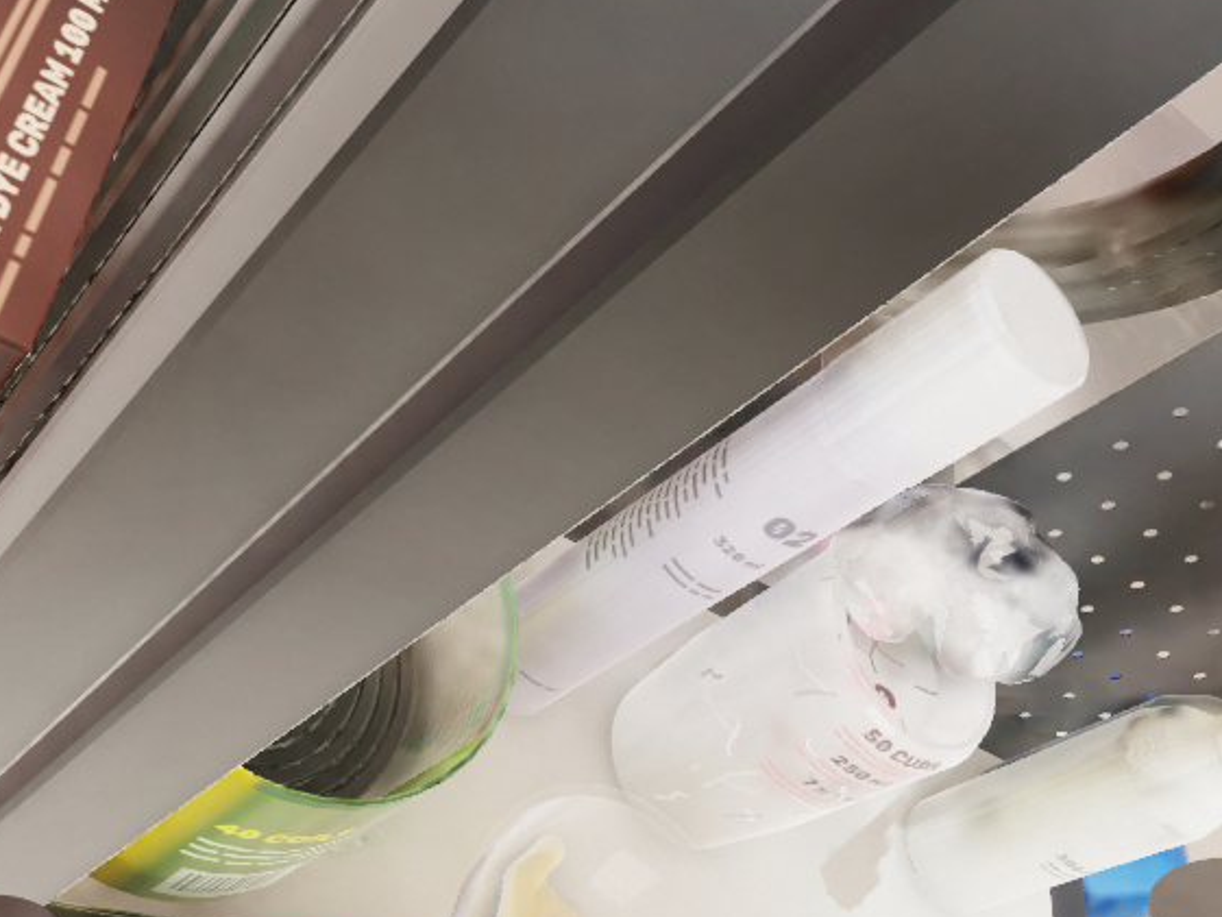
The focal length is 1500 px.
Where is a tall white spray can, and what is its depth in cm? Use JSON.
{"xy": [889, 412], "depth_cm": 44.9}
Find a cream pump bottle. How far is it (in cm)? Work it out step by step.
Pixel: (1175, 752)
Opposite edges: (1092, 729), (1135, 859)
Size in pixels = √((1135 - 1092)² + (859 - 729)²) = 137 px
True size ≈ 5.8 cm
Distance from the camera = focal length · true size / size in pixels = 1500 · 5.8 / 137 = 63.5 cm
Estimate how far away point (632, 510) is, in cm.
53.6
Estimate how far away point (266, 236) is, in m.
0.156
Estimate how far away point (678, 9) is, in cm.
12.9
